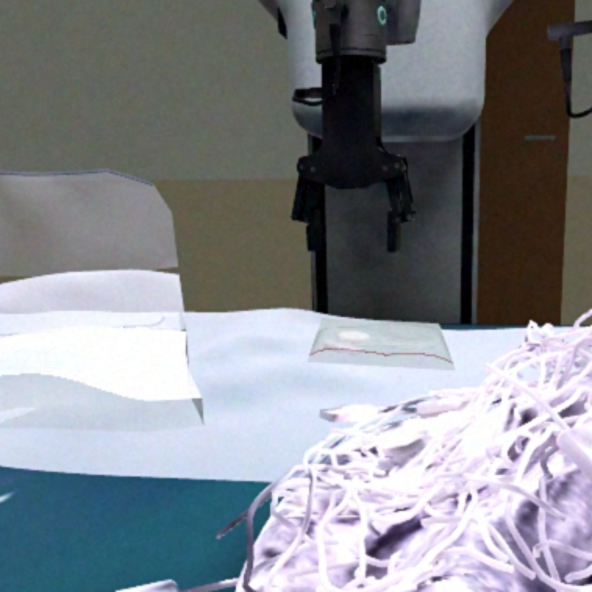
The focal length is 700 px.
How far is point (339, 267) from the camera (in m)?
0.943
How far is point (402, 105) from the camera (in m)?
0.721
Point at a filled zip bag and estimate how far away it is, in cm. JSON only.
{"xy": [338, 335], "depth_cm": 59.4}
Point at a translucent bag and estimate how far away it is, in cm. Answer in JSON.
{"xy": [82, 224], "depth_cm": 57.7}
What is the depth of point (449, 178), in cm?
90.7
